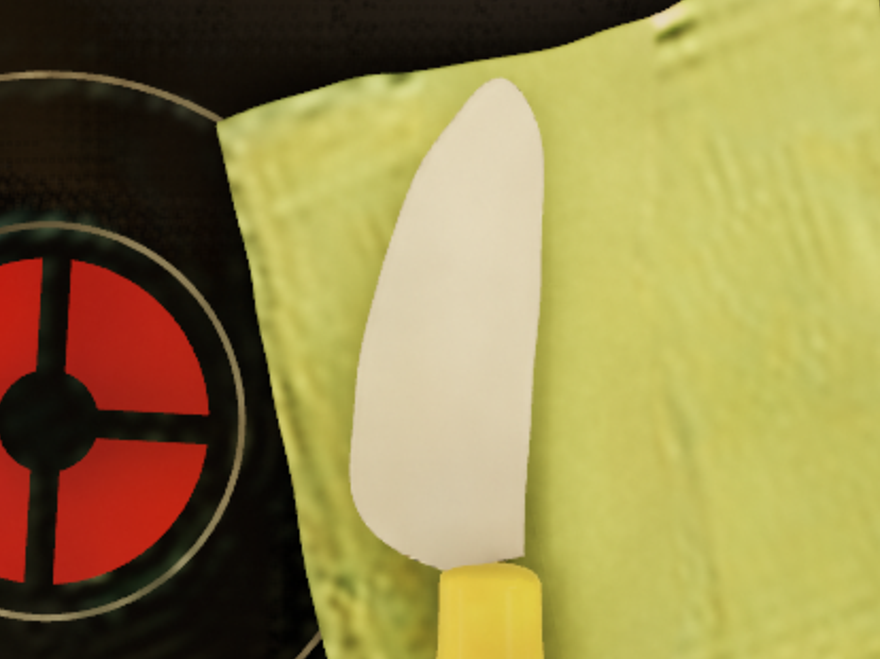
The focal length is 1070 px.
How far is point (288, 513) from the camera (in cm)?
16.7
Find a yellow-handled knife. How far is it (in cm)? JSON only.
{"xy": [449, 313], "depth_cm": 15.6}
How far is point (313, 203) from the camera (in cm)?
15.9
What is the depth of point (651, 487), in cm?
16.0
